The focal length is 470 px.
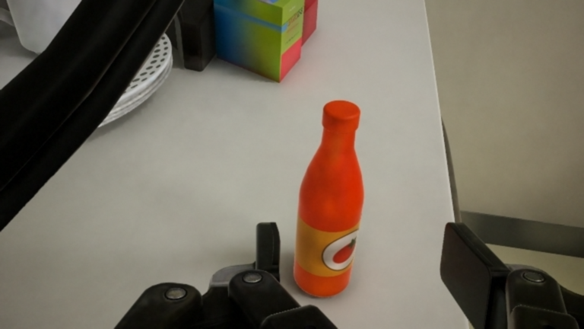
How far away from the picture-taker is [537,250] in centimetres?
147.3

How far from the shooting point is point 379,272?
275 millimetres

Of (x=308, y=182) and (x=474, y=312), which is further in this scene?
(x=308, y=182)

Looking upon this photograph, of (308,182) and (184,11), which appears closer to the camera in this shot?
(308,182)

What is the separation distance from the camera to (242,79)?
0.47m

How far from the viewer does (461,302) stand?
0.490 ft

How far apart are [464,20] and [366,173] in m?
0.92

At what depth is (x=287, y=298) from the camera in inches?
4.27

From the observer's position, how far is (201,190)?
1.077ft

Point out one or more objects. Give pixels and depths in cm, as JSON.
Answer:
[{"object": "orange red sauce bottle", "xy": [329, 179], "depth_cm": 21.5}, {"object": "plate", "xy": [150, 86], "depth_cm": 39.6}]

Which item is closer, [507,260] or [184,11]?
[184,11]

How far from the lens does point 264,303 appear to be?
0.350 feet

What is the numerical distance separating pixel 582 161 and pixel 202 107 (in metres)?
1.22

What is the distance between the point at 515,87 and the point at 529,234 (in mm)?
504

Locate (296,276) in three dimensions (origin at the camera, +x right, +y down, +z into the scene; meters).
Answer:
(0.002, 0.062, 0.261)

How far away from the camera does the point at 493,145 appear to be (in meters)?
1.30

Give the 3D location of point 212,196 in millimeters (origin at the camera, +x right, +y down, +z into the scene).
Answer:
(-54, 22, 324)

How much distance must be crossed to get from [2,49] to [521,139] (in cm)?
121.1
